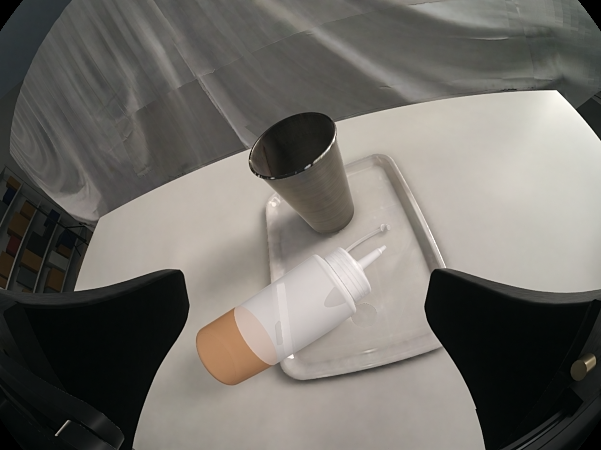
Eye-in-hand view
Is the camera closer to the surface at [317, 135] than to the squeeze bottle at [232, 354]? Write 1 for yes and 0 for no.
0

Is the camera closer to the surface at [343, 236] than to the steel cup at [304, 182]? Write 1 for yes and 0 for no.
0

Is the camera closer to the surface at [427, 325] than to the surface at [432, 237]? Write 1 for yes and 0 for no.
1

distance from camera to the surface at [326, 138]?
approx. 24.3 cm

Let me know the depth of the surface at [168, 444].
approx. 22.2 cm

